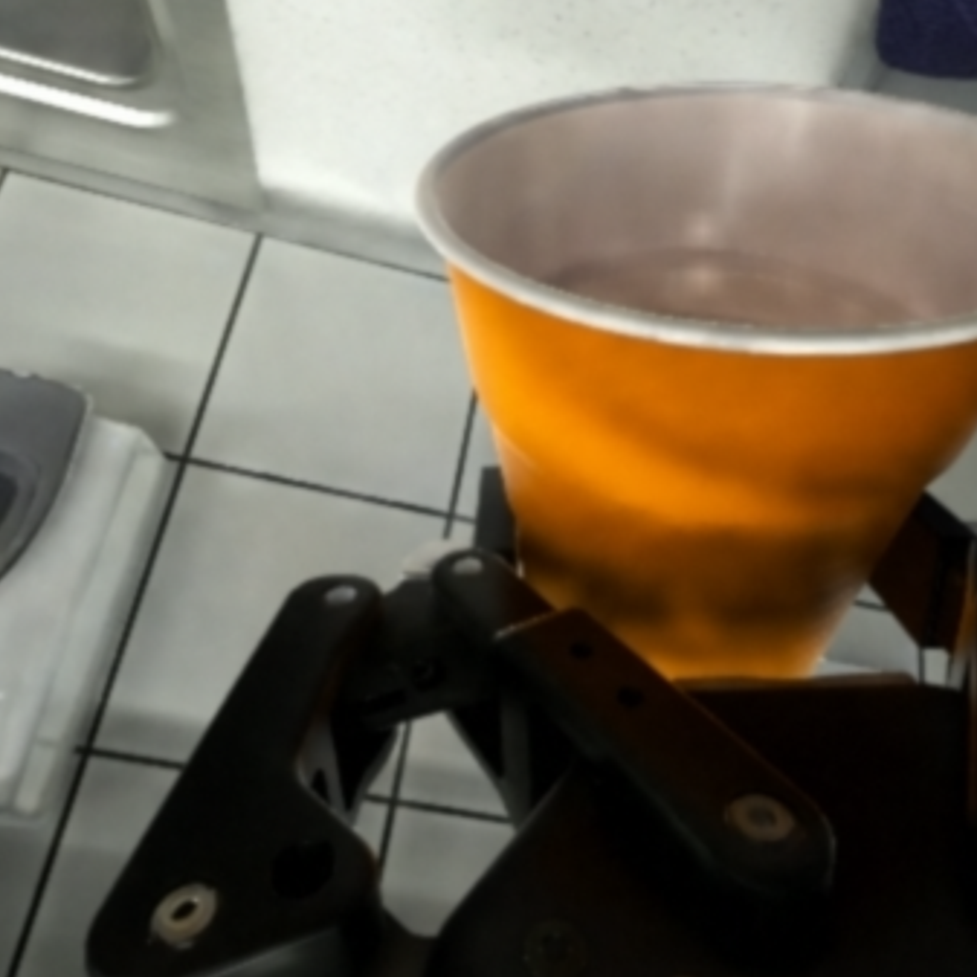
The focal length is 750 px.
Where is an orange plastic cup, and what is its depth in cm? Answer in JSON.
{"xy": [627, 323], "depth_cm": 7.5}
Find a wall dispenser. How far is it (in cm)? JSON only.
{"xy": [10, 430], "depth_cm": 43.4}
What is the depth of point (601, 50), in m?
0.401
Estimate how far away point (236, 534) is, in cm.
54.6
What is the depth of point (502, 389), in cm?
10.2
